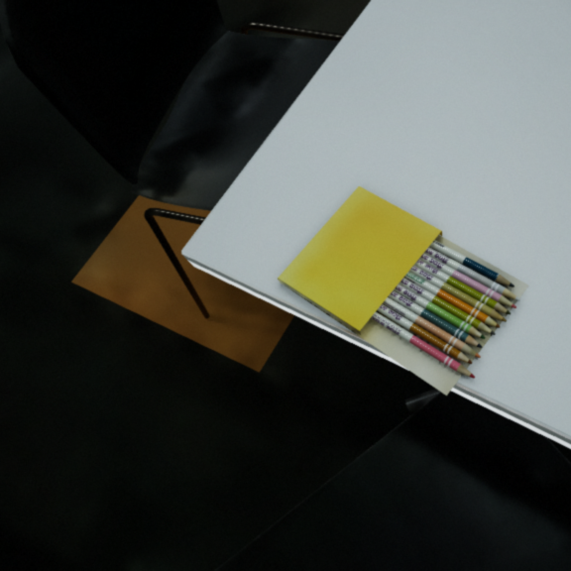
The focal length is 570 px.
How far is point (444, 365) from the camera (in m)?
0.467
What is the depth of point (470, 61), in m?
0.620
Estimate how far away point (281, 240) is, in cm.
55.1
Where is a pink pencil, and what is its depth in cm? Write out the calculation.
Location: (405, 336)
Opposite edges: (372, 314), (474, 377)
Apparent span = √((474 − 372)² + (377 − 314)²) = 120 px
Real span ≈ 10.0 cm
Distance = focal length × real span / apparent span = 570 × 10.0 / 120 = 47.5 cm
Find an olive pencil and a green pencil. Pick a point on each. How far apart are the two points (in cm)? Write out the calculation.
Olive pencil: at (453, 282), depth ≈ 49.2 cm
Green pencil: at (467, 329), depth ≈ 47.0 cm
Offset across the image ≈ 4.0 cm
Depth offset = 49.2 − 47.0 = 2.2 cm
Distance = √(offset across the image² + depth offset²) = √(4.0² + 2.2²) = 4.6 cm
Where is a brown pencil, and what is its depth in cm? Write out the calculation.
Location: (405, 323)
Opposite edges: (379, 307), (471, 363)
Apparent span = √((471 − 379)² + (363 − 307)²) = 108 px
Real span ≈ 9.1 cm
Distance = focal length × real span / apparent span = 570 × 9.1 / 108 = 48.0 cm
